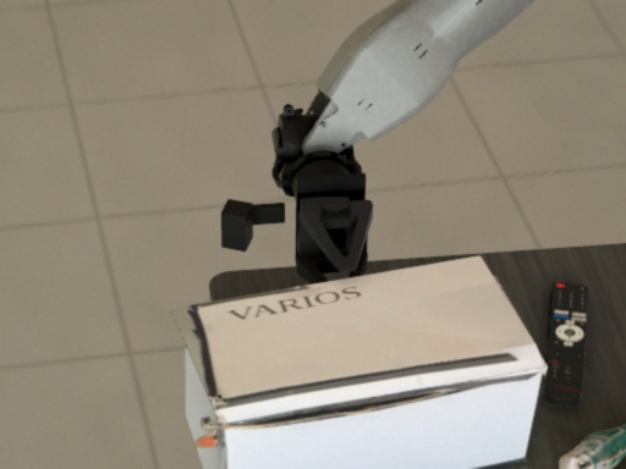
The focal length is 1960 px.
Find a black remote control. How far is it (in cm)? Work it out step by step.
Position in the image: (566, 308)
Endpoints: (546, 343), (585, 345)
Apparent size = sqrt((585 - 546)**2 + (345 - 343)**2) = 39 px
Real size ~ 3.8 cm
Depth = focal length * real size / apparent size = 1960 * 3.8 / 39 = 191.0 cm
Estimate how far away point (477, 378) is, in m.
1.69
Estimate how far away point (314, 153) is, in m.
1.89
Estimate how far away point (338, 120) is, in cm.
191.0
